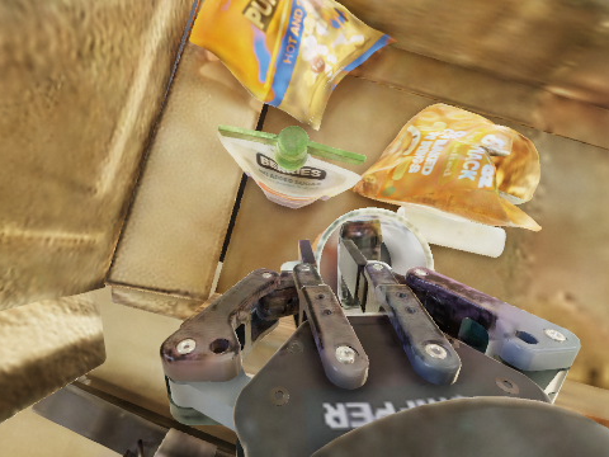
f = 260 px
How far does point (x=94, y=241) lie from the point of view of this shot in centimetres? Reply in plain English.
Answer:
It's about 16cm away.
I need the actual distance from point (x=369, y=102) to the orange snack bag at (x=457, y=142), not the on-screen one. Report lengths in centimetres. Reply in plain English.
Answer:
roughly 10cm
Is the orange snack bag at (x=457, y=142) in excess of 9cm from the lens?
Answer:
Yes.
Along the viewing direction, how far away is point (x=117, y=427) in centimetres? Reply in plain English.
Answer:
I'd say 48cm.
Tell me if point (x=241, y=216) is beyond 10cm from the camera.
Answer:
Yes.
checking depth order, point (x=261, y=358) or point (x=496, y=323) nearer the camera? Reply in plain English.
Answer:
Point (x=496, y=323) is closer to the camera.
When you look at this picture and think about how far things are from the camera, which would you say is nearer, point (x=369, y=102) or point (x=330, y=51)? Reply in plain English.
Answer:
Point (x=330, y=51) is nearer the lens.
